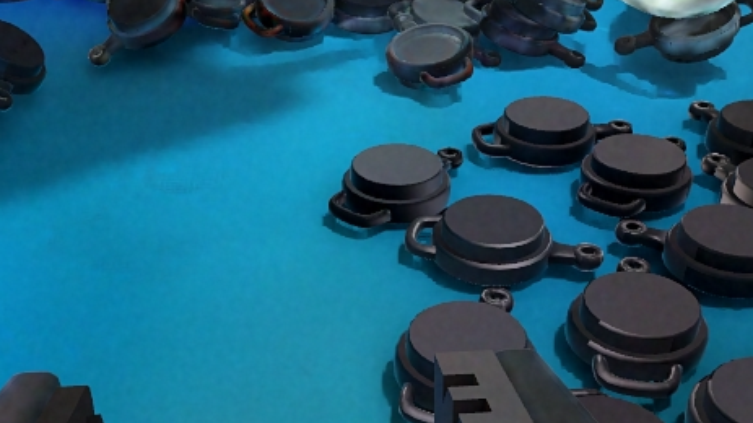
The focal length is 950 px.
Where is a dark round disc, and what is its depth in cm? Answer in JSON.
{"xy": [137, 7], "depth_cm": 28.4}
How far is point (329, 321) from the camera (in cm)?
18.4
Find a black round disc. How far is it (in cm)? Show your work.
Pixel: (652, 173)
Endpoints: (579, 175), (692, 175)
Size in the image = 692 − 579 = 113 px
Real size ≈ 2.5 cm
Depth = focal length × real size ÷ size in the image = 950 × 2.5 ÷ 113 = 21.0 cm
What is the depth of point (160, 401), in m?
0.167
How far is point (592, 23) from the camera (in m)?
0.288
